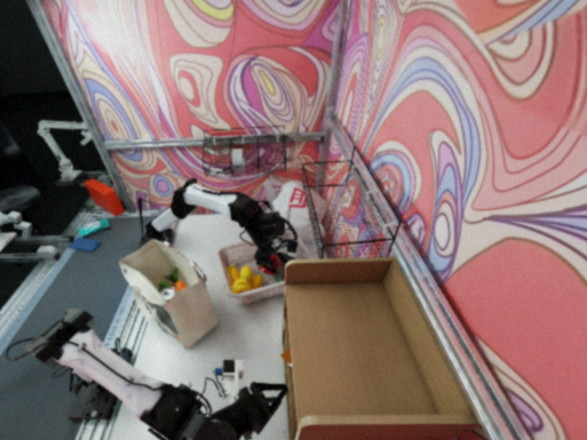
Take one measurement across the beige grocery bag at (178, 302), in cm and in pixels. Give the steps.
Physical span ≈ 35.4 cm
Endpoints: (142, 246), (201, 336)
Span in pixels = √((201 - 142)² + (336 - 246)²) = 108 px
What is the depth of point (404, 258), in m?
0.516
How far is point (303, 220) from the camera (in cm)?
113.8
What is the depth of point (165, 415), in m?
0.442
